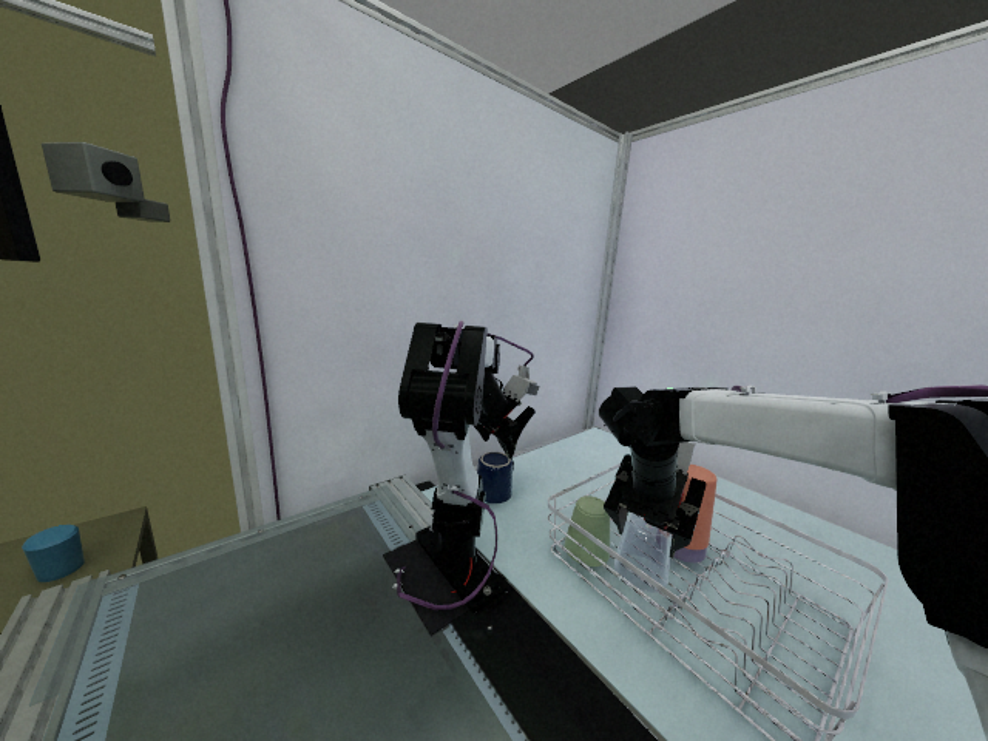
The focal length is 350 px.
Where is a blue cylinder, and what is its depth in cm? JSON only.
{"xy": [56, 550], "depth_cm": 65.0}
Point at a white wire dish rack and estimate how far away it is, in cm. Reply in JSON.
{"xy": [772, 669], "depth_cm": 36.4}
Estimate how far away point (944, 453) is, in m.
0.190
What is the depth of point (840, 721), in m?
0.349
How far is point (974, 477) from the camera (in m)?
0.181
